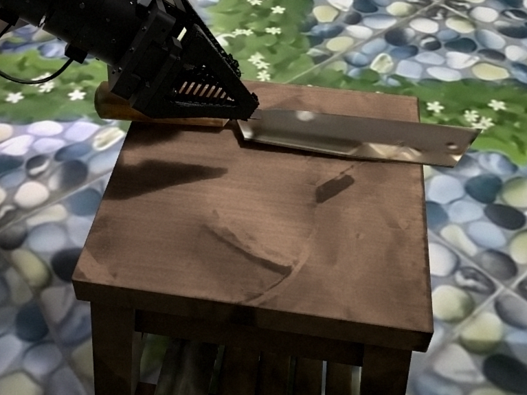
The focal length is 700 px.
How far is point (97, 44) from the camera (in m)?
0.47
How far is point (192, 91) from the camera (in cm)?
47.9
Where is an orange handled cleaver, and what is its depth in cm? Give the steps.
Pixel: (407, 143)
Opposite edges: (237, 125), (467, 148)
Span in pixels = √((467 - 237)² + (148 - 125)²) = 231 px
Real span ≈ 18.7 cm
Depth = focal length · real span / span in pixels = 700 · 18.7 / 231 = 56.7 cm
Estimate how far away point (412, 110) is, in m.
0.60
